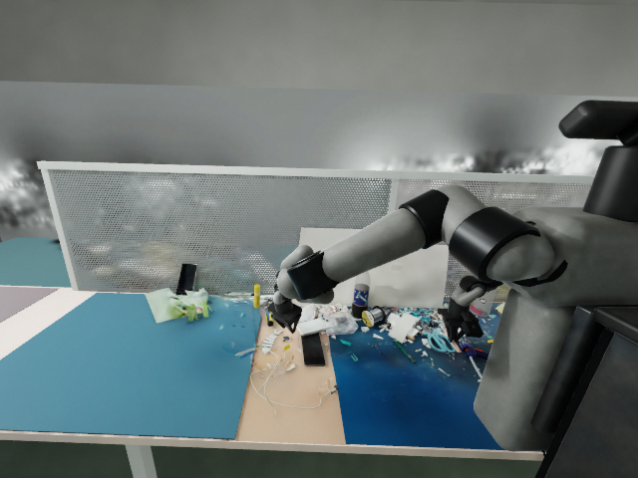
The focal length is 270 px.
Q: So how far away from us is the white phone at (322,325) in this picture in cm?
A: That's 103.2 centimeters.
Q: So how far away from us is the black phone at (318,358) in this picture in cm?
A: That's 88.2 centimeters.
Q: So how far away from us is the blue mat at (169,373) in this picture in cm?
A: That's 77.5 centimeters.
Q: So how far away from us is the pale green wrapper at (167,305) in this picture in cm?
A: That's 105.1 centimeters.
